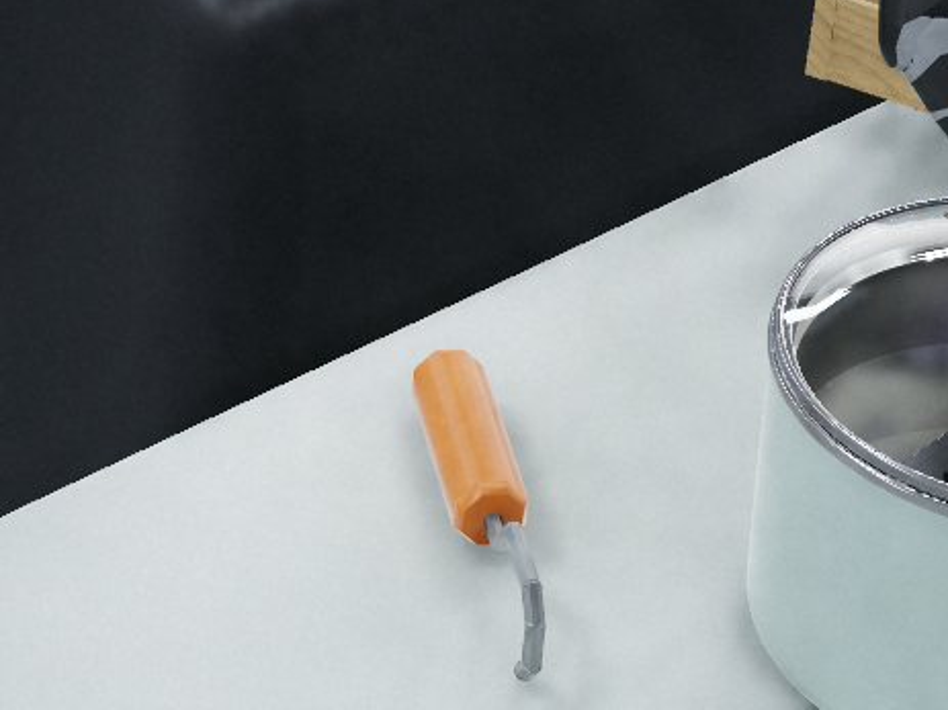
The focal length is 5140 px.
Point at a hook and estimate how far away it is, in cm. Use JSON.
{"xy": [478, 432], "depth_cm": 152.7}
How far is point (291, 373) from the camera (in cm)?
187.7
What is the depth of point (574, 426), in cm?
157.7
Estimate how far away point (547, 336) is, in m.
1.614
